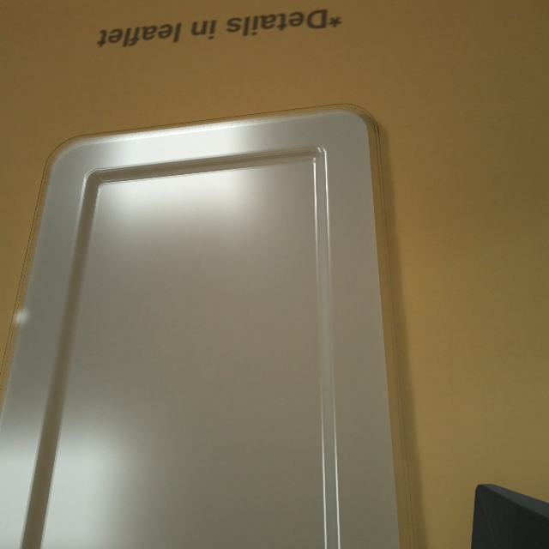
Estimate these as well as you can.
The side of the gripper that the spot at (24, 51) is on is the left.
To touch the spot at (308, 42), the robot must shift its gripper 0.024 metres right, 0.094 metres up and 0.166 metres forward.
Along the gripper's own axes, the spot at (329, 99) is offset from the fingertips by 0.030 metres right, 0.072 metres up and 0.146 metres forward.
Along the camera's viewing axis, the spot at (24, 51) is 0.275 metres out.
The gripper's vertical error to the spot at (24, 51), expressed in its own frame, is 0.094 metres up.
